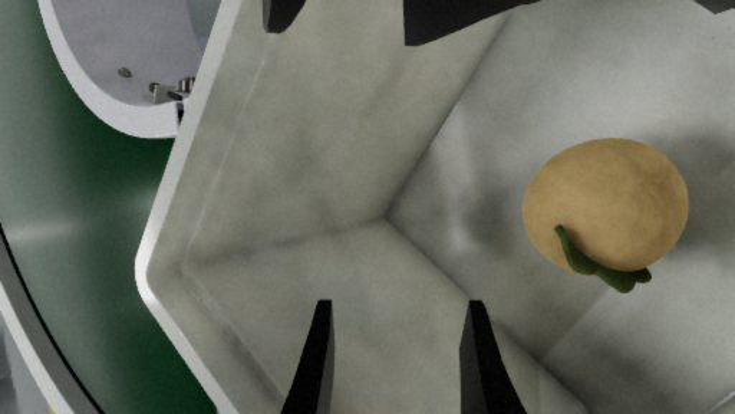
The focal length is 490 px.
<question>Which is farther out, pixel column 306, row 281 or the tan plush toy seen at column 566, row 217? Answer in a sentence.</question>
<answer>Checking pixel column 306, row 281 against the tan plush toy seen at column 566, row 217, the farther from the camera turns out to be pixel column 306, row 281.</answer>
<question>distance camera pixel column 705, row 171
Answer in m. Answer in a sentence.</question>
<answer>Pixel column 705, row 171 appears at a camera distance of 0.301m.</answer>
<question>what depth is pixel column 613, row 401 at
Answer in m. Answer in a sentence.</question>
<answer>From the lens, pixel column 613, row 401 is about 0.348m away.</answer>
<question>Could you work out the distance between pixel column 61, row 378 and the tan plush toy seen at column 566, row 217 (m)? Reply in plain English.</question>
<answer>Straight-line distance, pixel column 61, row 378 to the tan plush toy seen at column 566, row 217: 0.965m.</answer>
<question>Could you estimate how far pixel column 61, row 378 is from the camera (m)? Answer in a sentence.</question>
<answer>The z-distance from the camera to pixel column 61, row 378 is 0.893m.</answer>
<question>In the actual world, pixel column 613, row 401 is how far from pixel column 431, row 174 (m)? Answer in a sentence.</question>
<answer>A string stretched from pixel column 613, row 401 to pixel column 431, row 174 would measure 0.213m.</answer>
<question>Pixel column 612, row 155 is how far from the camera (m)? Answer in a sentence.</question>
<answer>Looking through the camera, pixel column 612, row 155 is about 0.258m away.</answer>
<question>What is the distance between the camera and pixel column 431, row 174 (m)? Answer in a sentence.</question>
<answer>By my estimate, pixel column 431, row 174 is 0.412m from the camera.</answer>
